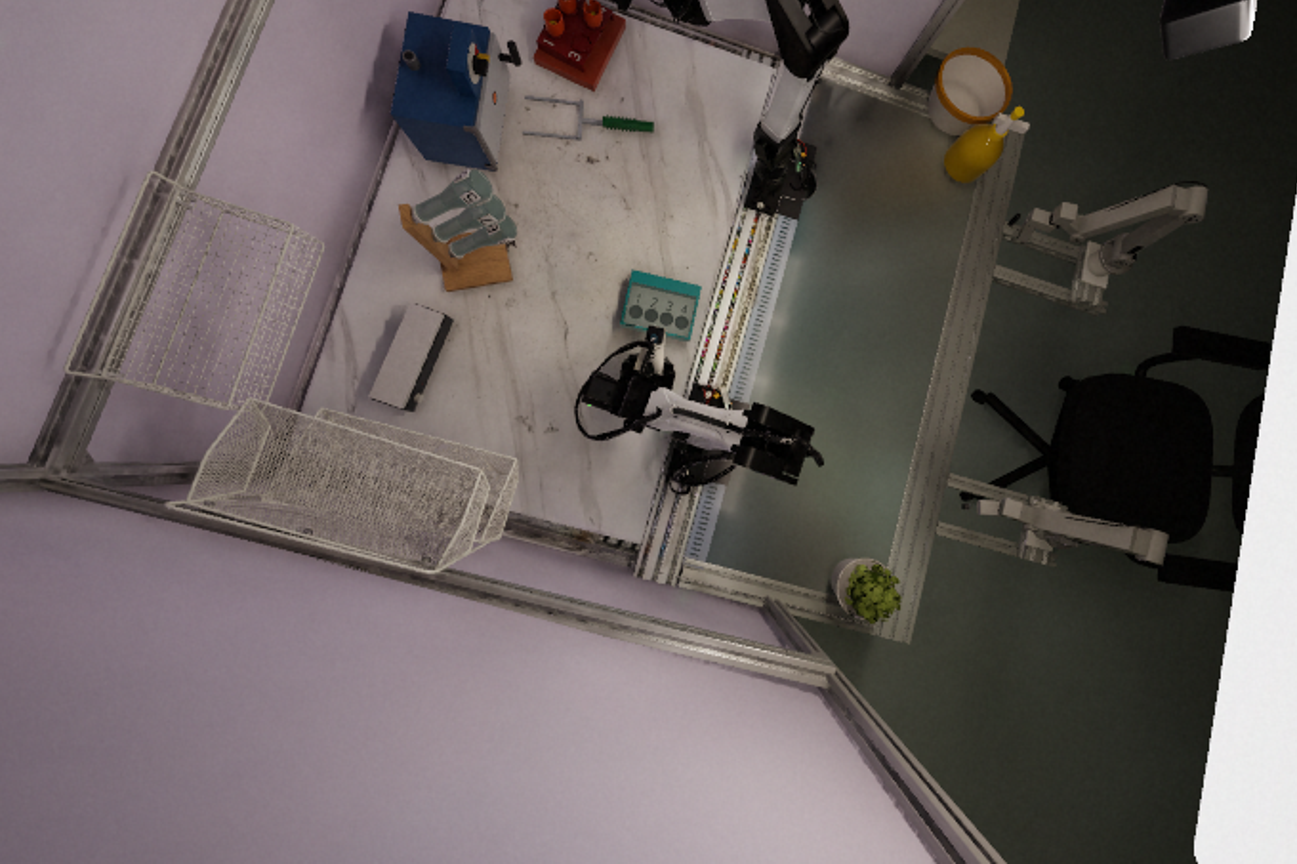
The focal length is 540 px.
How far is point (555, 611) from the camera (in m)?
0.707
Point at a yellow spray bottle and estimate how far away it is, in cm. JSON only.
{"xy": [981, 149], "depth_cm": 116.7}
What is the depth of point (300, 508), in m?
0.766
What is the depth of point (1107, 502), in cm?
156.6
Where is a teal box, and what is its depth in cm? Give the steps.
Position in the image: (653, 309)
Opposite edges: (625, 298), (695, 314)
Span in the image = sqrt((695 - 625)^2 + (314 - 298)^2) = 72 px
Actual span ≈ 14.6 cm
Depth = focal length * actual span / span in the image = 540 * 14.6 / 72 = 109.5 cm
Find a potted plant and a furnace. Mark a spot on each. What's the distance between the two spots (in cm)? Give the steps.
Potted plant: pixel (876, 592), depth ≈ 100.3 cm
Furnace: pixel (470, 60), depth ≈ 93.6 cm
Difference in the image plane ≈ 118.0 cm
Depth difference = 100.3 - 93.6 = 6.7 cm
Straight-line distance = sqrt(difference in the image plane^2 + depth difference^2) = sqrt(118.0^2 + 6.7^2) = 118.2 cm
